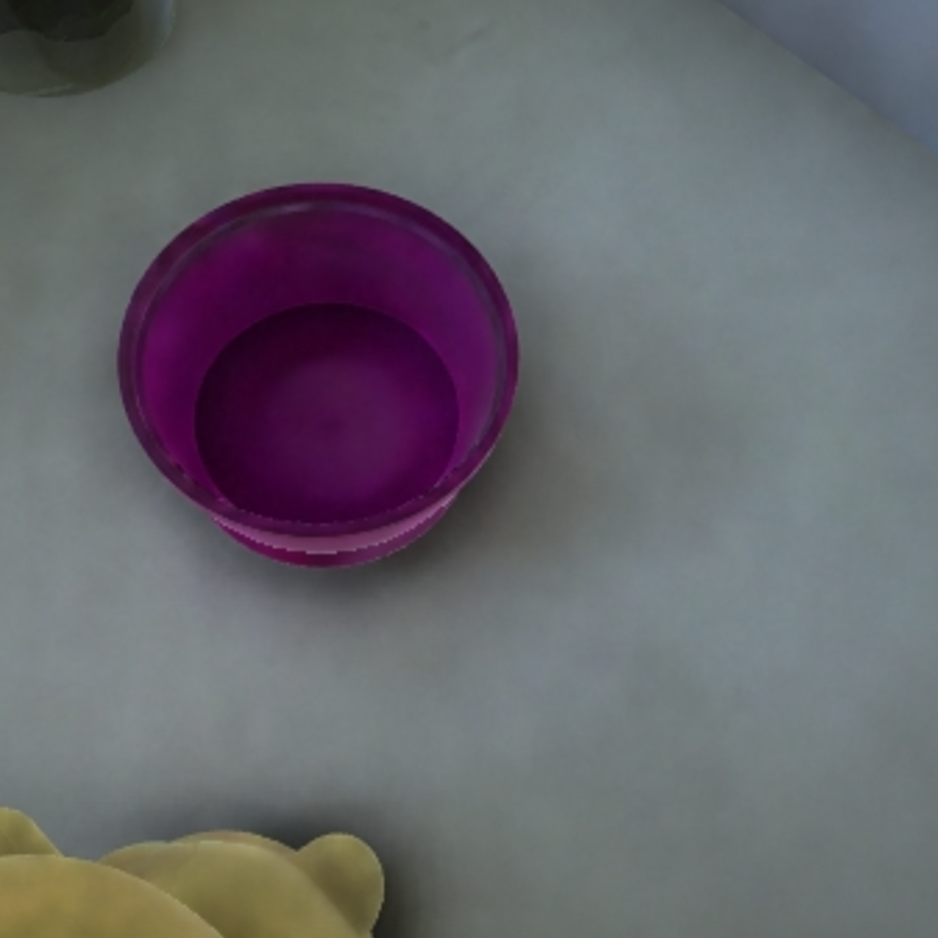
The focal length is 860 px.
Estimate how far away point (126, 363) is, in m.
0.122
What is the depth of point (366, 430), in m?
0.155
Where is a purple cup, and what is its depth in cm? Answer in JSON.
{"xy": [324, 393], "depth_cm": 15.8}
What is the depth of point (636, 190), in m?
0.191
